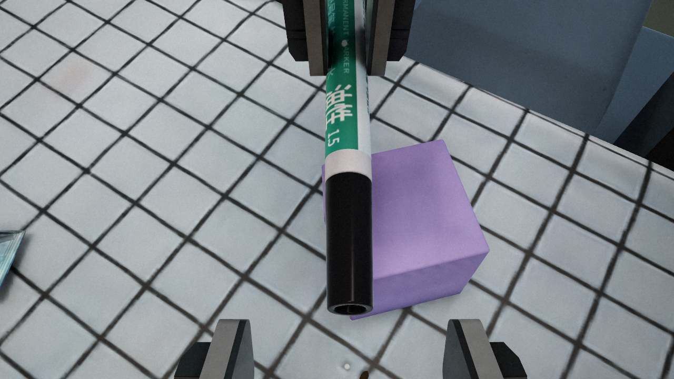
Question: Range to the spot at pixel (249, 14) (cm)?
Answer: About 43.6 centimeters

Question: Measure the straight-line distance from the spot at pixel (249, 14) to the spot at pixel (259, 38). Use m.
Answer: About 0.030 meters

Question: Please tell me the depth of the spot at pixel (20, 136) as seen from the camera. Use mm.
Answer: About 375 millimeters

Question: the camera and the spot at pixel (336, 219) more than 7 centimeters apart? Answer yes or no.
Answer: Yes

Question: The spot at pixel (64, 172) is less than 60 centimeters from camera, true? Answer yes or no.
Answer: Yes

